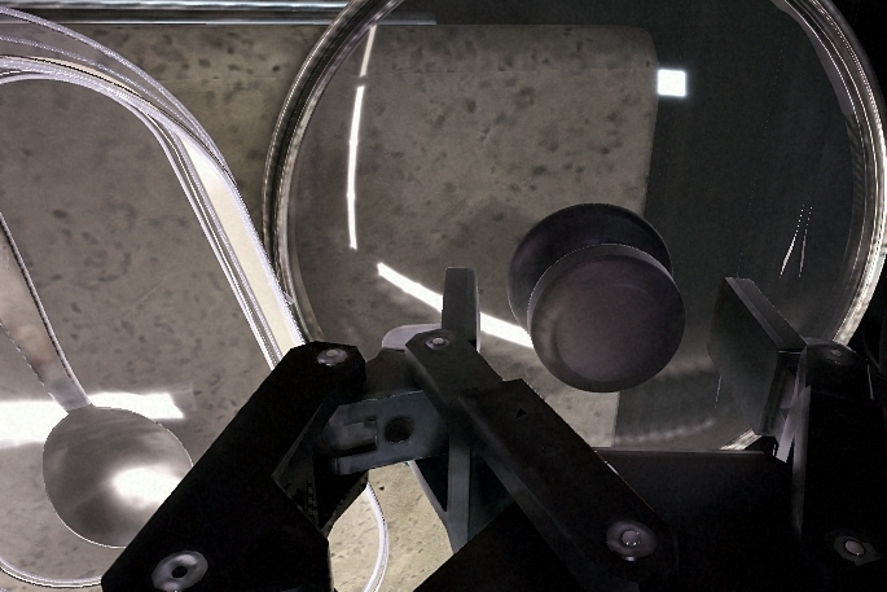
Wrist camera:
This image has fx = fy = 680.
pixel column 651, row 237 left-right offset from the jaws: 2.0 cm to the right
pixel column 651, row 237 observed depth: 19.0 cm
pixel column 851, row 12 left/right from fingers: 8.0 cm to the right
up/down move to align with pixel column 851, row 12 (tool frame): 6.6 cm up
